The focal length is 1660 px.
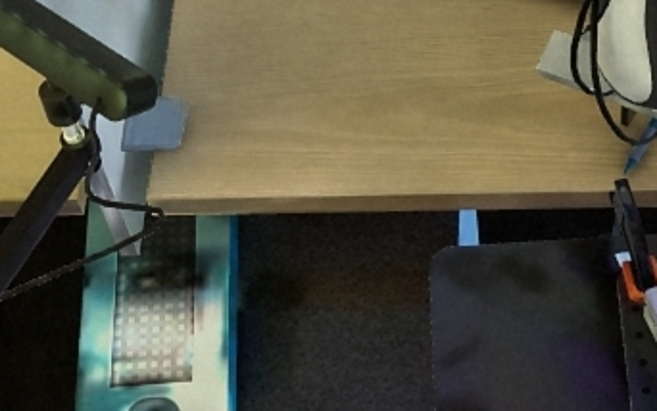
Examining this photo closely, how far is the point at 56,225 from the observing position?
8.228 ft

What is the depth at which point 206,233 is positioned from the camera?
67.63 inches

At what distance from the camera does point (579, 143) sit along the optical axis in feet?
5.044

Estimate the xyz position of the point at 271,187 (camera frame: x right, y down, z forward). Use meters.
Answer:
(-0.053, -0.017, 1.551)

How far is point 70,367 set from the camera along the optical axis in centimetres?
237.1

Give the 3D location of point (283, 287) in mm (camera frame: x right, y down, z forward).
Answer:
(-47, 85, 1727)

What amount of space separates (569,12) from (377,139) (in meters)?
0.231

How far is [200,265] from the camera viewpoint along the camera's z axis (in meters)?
1.697

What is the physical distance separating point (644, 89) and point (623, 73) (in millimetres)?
19

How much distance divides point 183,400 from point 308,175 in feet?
0.848

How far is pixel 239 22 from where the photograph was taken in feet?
5.461

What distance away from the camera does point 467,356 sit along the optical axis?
1.418 metres

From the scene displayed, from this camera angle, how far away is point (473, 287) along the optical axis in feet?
4.770

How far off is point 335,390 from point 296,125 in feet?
0.893

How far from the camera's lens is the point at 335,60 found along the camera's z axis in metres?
1.623

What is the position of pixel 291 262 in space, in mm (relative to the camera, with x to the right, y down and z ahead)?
(-39, 59, 1742)
